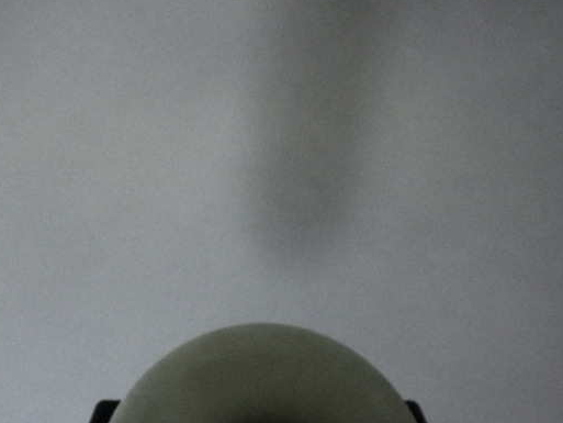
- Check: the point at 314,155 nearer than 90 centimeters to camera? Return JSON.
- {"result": true}
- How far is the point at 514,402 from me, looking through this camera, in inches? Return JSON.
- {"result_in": 13.3}
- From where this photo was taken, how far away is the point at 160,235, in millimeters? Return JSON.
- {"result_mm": 346}
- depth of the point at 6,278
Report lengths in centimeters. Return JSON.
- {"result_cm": 33.8}
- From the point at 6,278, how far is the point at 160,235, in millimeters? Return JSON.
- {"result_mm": 85}
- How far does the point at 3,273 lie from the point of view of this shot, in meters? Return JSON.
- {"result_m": 0.339}
